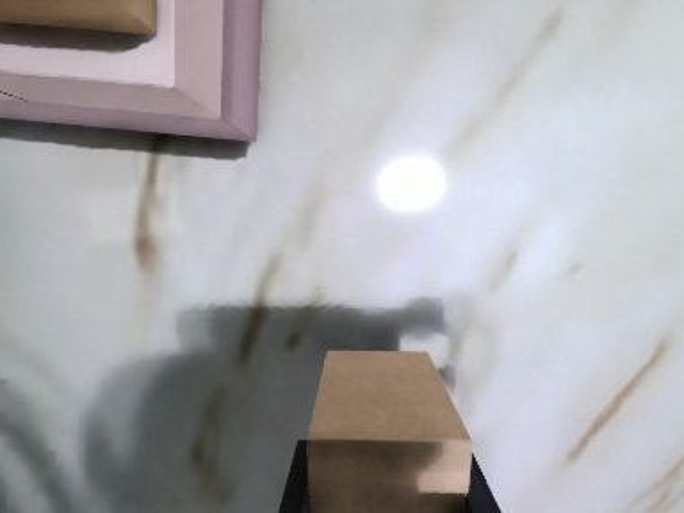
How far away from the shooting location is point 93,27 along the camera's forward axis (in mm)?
78

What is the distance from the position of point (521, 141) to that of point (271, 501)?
0.802 ft

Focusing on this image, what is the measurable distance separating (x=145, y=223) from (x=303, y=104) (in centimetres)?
10.3

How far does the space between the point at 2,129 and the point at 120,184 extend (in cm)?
6.3

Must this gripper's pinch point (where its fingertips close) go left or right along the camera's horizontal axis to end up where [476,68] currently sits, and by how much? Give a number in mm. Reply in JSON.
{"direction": "right", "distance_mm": 51}

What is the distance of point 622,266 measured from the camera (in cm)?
14.6

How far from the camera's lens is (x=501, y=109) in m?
0.140

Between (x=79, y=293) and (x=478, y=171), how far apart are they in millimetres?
221

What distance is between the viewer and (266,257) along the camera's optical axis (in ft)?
0.522

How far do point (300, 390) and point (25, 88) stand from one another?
0.535 feet

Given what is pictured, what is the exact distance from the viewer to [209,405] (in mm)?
174

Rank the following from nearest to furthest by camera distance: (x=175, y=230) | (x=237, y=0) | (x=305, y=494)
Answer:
(x=305, y=494), (x=237, y=0), (x=175, y=230)

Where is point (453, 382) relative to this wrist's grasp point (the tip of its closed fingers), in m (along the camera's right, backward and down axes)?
(0.049, -0.063, 0.002)

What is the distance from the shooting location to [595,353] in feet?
0.503

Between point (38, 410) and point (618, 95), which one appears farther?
point (38, 410)

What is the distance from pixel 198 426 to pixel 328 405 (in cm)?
13.1

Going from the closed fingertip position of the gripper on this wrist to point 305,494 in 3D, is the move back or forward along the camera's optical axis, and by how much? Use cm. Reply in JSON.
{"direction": "back", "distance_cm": 2.2}

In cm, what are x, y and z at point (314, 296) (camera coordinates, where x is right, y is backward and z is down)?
(-1.4, -16.0, 2.2)

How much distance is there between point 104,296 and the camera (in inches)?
6.65

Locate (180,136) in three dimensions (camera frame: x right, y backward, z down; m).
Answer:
(-0.079, -0.154, -0.060)

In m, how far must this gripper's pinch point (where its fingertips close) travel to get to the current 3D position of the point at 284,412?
0.088

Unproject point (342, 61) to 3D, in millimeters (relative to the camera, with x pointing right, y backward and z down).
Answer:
(1, -143, -93)

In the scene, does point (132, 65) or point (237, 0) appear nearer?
point (132, 65)

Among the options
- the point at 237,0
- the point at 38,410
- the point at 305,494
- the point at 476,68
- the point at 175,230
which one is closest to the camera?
the point at 305,494

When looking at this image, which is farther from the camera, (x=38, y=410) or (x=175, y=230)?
(x=38, y=410)

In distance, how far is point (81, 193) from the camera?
0.530 feet

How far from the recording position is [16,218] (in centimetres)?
16.6
